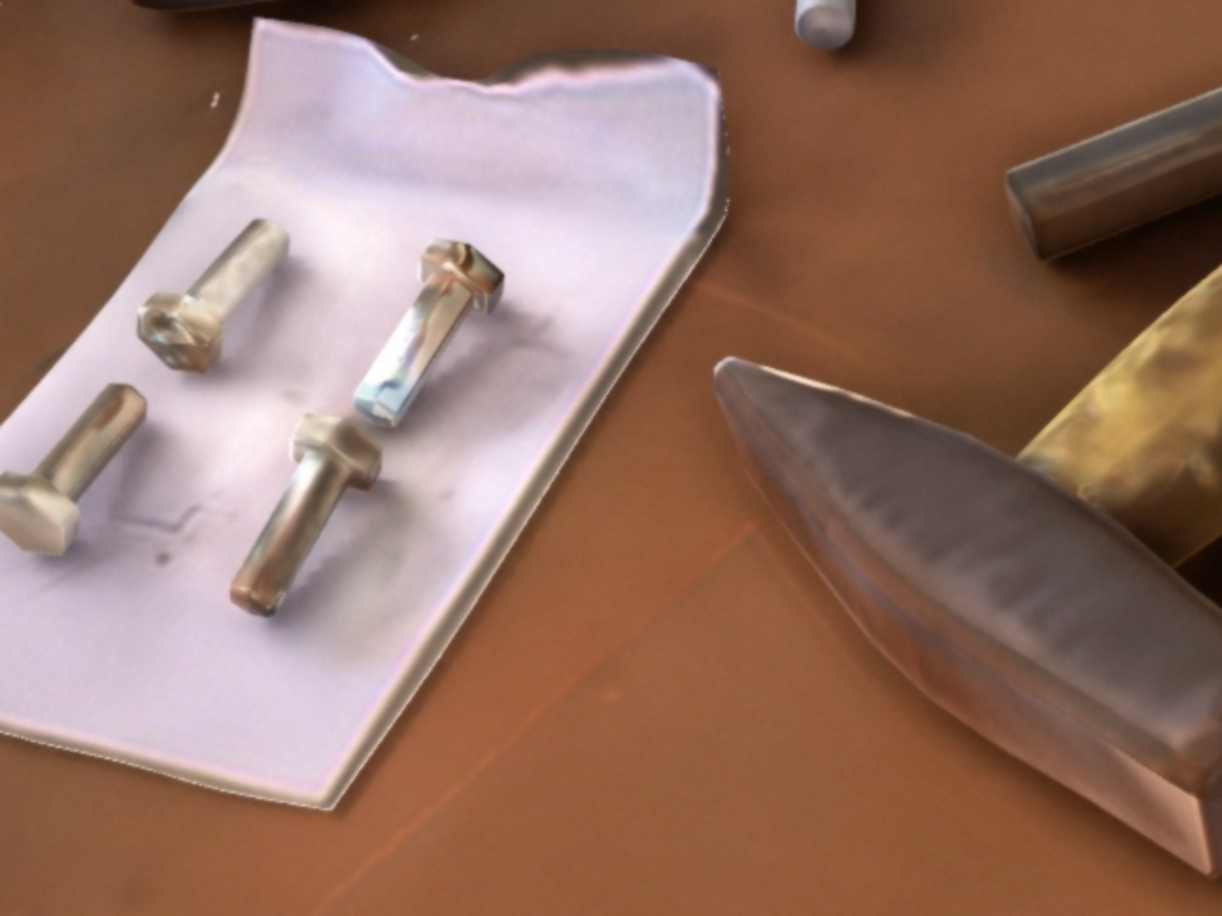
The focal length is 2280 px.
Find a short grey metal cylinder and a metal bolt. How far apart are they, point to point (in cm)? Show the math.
Short grey metal cylinder: at (1200, 138), depth: about 34.8 cm
Metal bolt: at (101, 431), depth: about 36.3 cm
Offset in the image plane: about 17.9 cm
Depth offset = 36.3 - 34.8 = 1.5 cm
Total distance = sqrt(offset in the image plane^2 + depth offset^2) = sqrt(17.9^2 + 1.5^2) = 18.0 cm
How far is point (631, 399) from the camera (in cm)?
35.5
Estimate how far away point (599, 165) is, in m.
0.388
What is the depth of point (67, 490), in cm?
35.6
